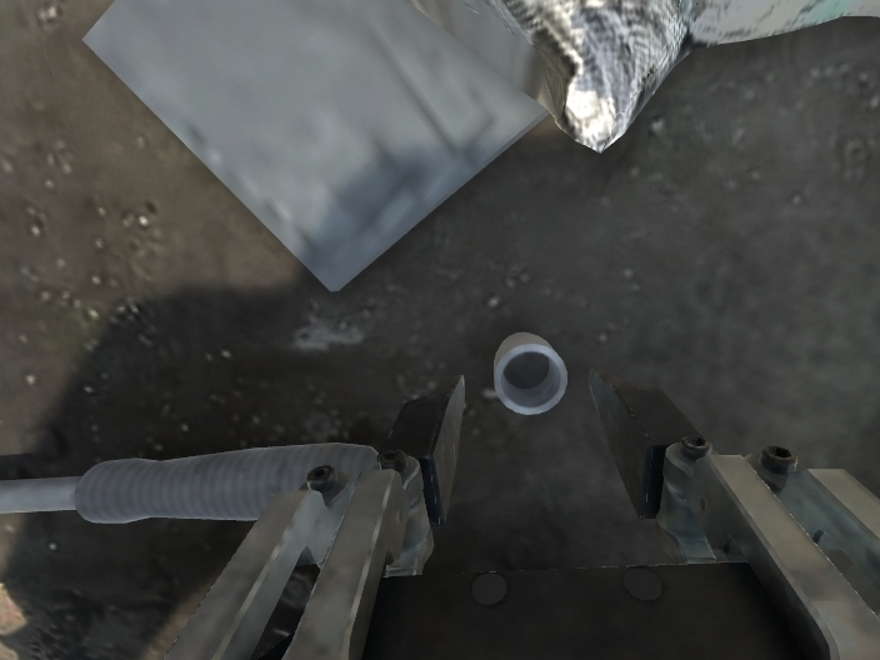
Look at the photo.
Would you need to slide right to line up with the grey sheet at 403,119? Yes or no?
no

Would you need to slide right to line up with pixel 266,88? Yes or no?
no

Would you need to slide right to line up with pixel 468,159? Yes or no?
no

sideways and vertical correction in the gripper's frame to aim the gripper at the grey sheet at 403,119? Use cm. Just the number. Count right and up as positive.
(-4.8, 8.7)

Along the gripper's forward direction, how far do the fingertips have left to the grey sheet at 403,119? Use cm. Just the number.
4.6

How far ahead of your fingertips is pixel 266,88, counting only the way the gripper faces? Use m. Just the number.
0.047

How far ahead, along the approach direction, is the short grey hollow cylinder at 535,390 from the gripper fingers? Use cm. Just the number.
1.5

